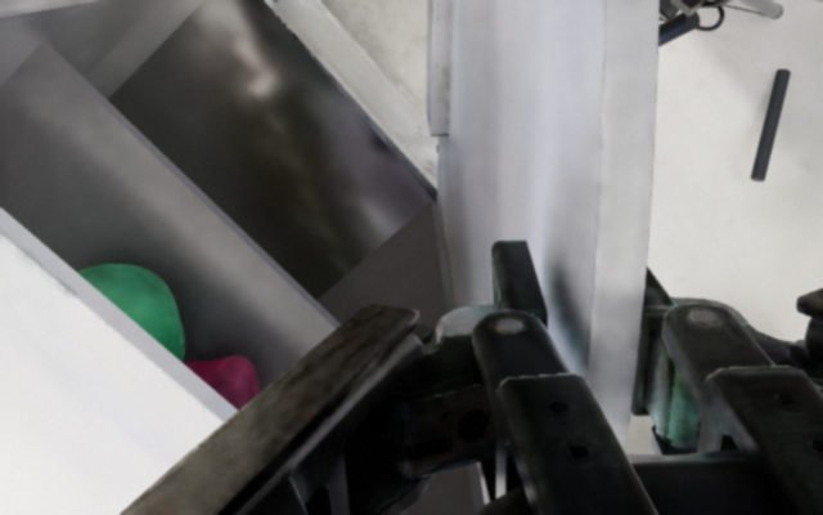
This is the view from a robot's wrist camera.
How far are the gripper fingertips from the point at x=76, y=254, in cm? roughly 26.4 cm
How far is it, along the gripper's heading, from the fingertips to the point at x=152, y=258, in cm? 17.6 cm ahead.
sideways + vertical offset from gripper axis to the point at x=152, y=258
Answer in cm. The in-plane displacement from the gripper axis to the point at x=152, y=258 amounts to 15.1 cm to the left and 7.0 cm down.
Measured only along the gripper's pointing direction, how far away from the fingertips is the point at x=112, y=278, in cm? The point at x=112, y=278: 14.0 cm.
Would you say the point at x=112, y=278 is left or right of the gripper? Left for the point at x=112, y=278.
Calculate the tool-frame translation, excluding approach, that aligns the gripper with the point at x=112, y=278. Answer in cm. In gripper coordinates, pointing the fingers straight at the point at x=112, y=278 calls for a shift of 15.6 cm to the left and 6.3 cm down.
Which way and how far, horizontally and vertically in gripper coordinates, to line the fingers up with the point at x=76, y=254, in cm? Move 18.5 cm to the left and 6.7 cm down.
